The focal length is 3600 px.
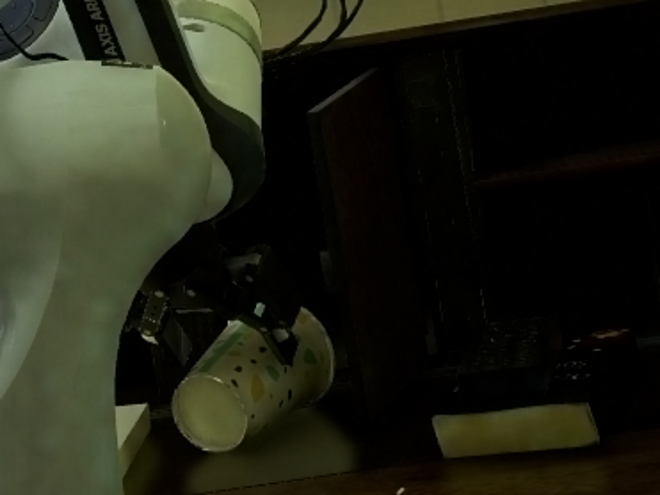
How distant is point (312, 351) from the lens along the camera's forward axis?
100.73 inches

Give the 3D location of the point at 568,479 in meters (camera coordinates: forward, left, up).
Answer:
(2.347, -0.155, -0.151)

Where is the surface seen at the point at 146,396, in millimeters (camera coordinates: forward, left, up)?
(2696, 137, -111)

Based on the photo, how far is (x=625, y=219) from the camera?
2.87 meters

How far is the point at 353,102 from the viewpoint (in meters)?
2.54

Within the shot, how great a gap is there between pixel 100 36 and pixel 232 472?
0.40 metres

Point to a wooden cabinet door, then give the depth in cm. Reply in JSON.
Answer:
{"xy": [369, 202], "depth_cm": 255.0}

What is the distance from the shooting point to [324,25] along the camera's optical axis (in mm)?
2665

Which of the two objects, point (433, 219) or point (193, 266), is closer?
point (193, 266)

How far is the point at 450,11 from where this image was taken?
2632 millimetres

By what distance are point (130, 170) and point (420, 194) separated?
0.82 meters

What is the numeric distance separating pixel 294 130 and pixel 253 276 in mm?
444

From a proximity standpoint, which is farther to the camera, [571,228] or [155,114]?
[571,228]

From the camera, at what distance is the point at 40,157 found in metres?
1.82

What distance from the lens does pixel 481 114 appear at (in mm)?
2855

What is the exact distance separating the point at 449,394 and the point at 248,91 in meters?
0.29

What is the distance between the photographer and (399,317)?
2.59 m

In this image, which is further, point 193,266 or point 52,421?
point 193,266

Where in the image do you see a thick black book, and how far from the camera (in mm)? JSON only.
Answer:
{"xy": [589, 403], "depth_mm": 2377}
